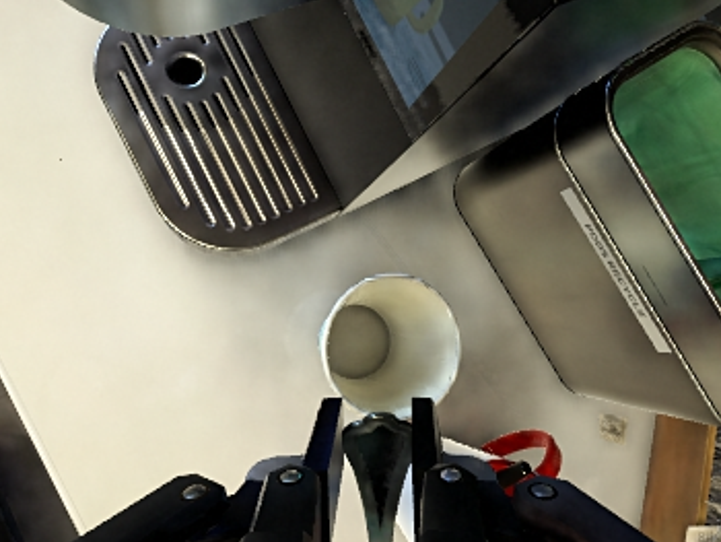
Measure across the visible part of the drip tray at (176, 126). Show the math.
Physical size ≈ 12.0 cm
Edges: (134, 165), (284, 90)
Size in pixels = √((284 - 134)² + (165 - 90)²) = 168 px
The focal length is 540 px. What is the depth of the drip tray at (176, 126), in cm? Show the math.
Distance = focal length × physical size / size in pixels = 540 × 12.0 / 168 = 38.6 cm
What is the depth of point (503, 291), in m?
0.485
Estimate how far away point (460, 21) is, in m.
0.182
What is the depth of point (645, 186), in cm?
28.3
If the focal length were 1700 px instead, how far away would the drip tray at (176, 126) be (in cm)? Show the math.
Distance = focal length × physical size / size in pixels = 1700 × 12.0 / 168 = 121.4 cm
